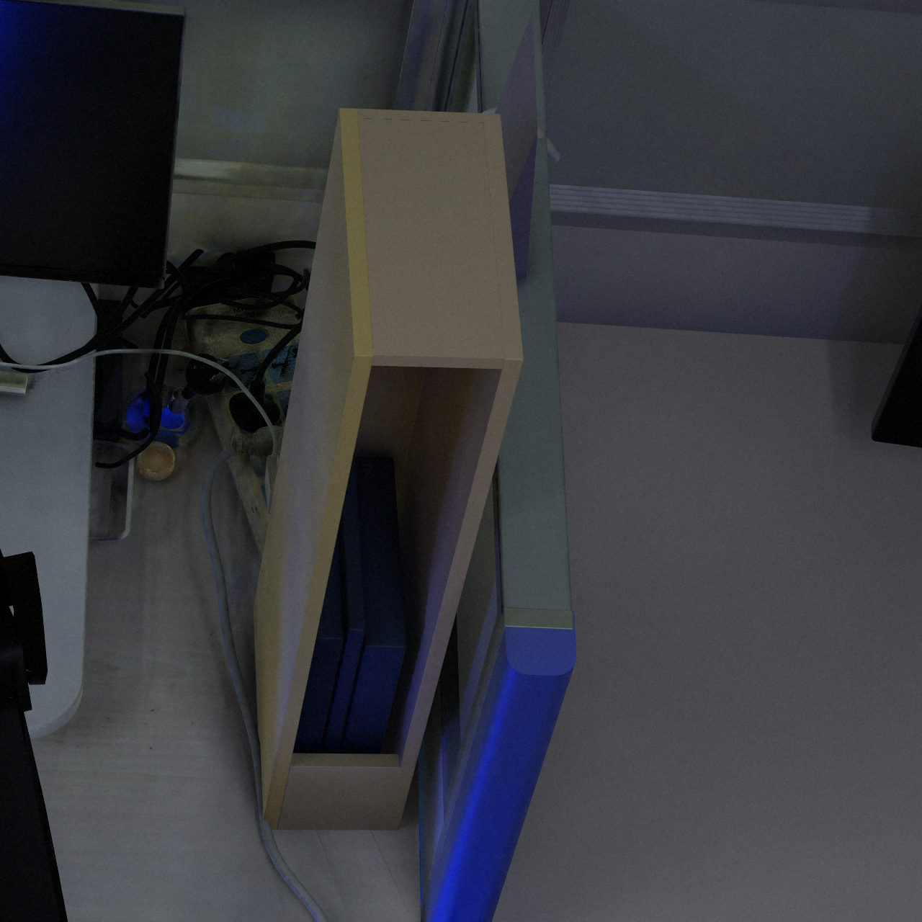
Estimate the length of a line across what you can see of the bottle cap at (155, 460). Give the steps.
Actual span: about 3.2 cm
Endpoints: (155, 441), (155, 480)
Apparent span = 480 - 441 = 39 px
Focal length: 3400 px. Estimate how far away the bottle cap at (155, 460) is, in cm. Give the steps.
Distance = focal length * actual span / apparent span = 3400 * 3.2 / 39 = 279.0 cm
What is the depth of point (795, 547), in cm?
278.4
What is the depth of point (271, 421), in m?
2.74
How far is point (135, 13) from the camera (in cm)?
241.0
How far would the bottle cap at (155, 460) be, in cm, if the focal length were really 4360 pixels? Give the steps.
Distance = focal length * actual span / apparent span = 4360 * 3.2 / 39 = 357.7 cm
